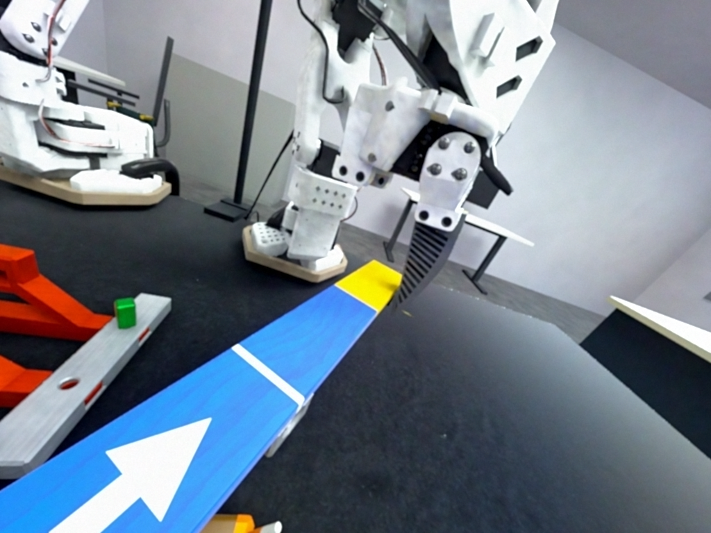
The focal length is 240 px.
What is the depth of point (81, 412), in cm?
10.2
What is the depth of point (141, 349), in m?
0.138
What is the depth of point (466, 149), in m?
0.089
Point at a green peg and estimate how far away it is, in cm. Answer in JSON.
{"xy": [128, 317], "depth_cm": 13.0}
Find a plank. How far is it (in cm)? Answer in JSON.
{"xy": [141, 467], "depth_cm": 4.2}
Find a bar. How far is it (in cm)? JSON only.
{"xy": [38, 425], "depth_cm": 8.9}
